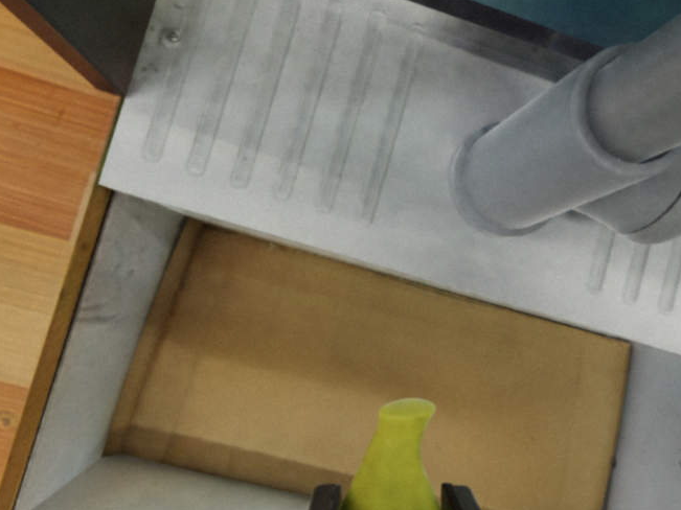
Q1. Is pixel (217, 300) or is pixel (621, 46) the farther one from the camera?
A. pixel (621, 46)
B. pixel (217, 300)
A1. B. pixel (217, 300)

Q2. Can you estimate how far pixel (252, 156) is from pixel (217, 300)?
A. 6.5 cm
B. 12.0 cm
A2. B. 12.0 cm

Q3. I want to know how far pixel (455, 52) is from the camera.
A. 16.8 cm
B. 75.5 cm
C. 160.1 cm
D. 35.6 cm
A3. A. 16.8 cm

Q4. What distance separates pixel (523, 317) from the camera?
A. 26.0 cm
B. 12.5 cm
A4. A. 26.0 cm

